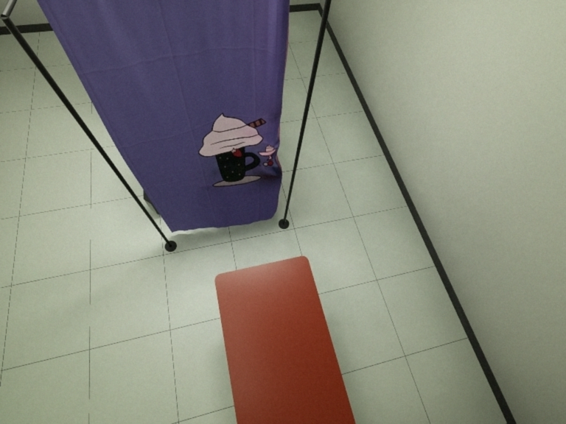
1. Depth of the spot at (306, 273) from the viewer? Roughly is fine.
199 cm
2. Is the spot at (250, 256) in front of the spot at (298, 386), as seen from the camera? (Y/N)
N
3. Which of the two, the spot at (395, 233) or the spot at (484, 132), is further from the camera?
The spot at (395, 233)
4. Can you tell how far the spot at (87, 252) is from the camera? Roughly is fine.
267 cm
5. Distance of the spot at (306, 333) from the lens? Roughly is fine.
183 cm
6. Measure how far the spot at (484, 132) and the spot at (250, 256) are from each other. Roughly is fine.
199 cm
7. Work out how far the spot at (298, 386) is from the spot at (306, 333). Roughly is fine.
27 cm
